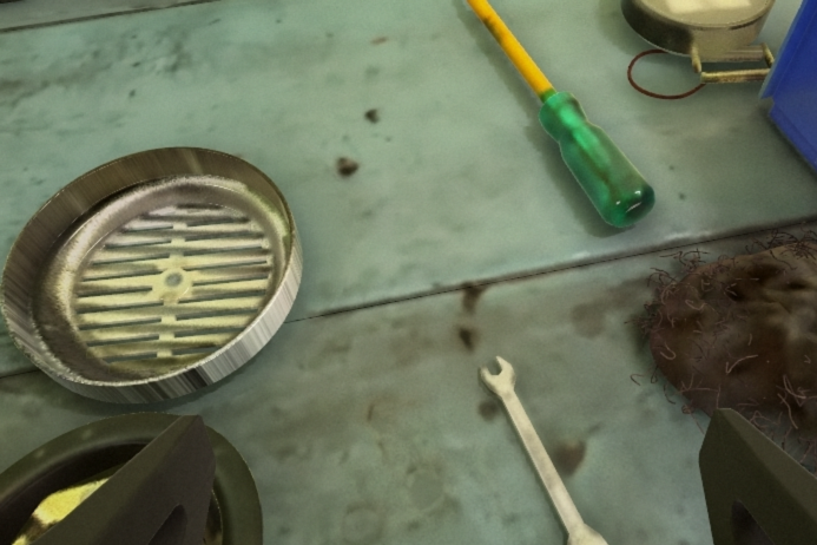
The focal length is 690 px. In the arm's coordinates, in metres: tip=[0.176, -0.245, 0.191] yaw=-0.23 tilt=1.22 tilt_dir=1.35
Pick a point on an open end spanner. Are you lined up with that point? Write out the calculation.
Open end spanner: pixel (581, 534)
Going straight down, the gripper lands: below the image
Gap right in the image ≈ 0.044 m
Gap up in the image ≈ 0.010 m
Image right, in the arm's axes = (cos(yaw), sin(yaw)) = (cos(-0.23), sin(-0.23)) = (0.974, -0.228)
Image up, in the arm's axes = (-sin(yaw), cos(yaw)) = (0.228, 0.974)
Move = gap right * image right + gap up * image up = 0.044 * (0.974, -0.228) + 0.010 * (0.228, 0.974) = (0.045, 0.000) m
New position = tip + move = (0.176, -0.245) + (0.045, 0.000) = (0.221, -0.245) m
Distance to move = sqrt(0.045^2 + 0.000^2) = 0.045 m
Lined up (within 0.02 m)? 0.045 >= 0.02, so no
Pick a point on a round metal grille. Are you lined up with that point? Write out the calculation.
Round metal grille: pixel (98, 218)
Going straight down, the gripper lands: below the image
Gap right in the image ≈ -0.163 m
Gap up in the image ≈ 0.147 m
Image right, in the arm's axes = (cos(yaw), sin(yaw)) = (cos(-0.23), sin(-0.23)) = (0.974, -0.228)
Image up, in the arm's axes = (-sin(yaw), cos(yaw)) = (0.228, 0.974)
Move = gap right * image right + gap up * image up = -0.163 * (0.974, -0.228) + 0.147 * (0.228, 0.974) = (-0.125, 0.180) m
New position = tip + move = (0.176, -0.245) + (-0.125, 0.180) = (0.051, -0.065) m
Distance to move = sqrt((-0.125)^2 + 0.180^2) = 0.219 m
Lined up (within 0.02 m)? 0.219 >= 0.02, so no
